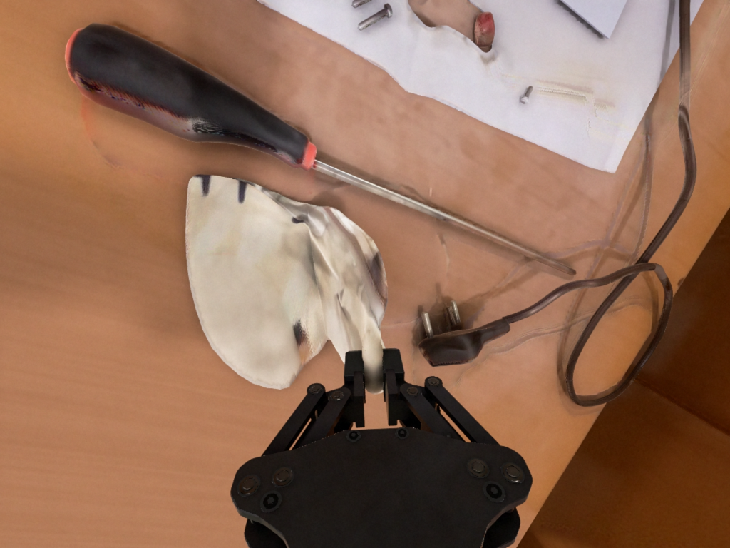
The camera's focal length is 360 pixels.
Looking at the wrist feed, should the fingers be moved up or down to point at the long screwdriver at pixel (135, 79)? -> Up.
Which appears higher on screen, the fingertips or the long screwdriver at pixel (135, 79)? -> The long screwdriver at pixel (135, 79).
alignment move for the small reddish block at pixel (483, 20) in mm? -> Right 72 mm / up 155 mm.
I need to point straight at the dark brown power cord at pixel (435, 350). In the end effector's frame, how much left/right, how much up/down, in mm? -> Right 48 mm / down 46 mm.
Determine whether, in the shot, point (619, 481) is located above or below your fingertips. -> Below.
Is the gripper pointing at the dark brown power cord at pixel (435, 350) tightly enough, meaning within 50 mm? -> Nope.
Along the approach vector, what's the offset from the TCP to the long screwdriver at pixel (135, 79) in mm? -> 45 mm.
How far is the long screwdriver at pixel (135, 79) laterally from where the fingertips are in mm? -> Left 105 mm.
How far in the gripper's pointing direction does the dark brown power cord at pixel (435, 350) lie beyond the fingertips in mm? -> 60 mm.
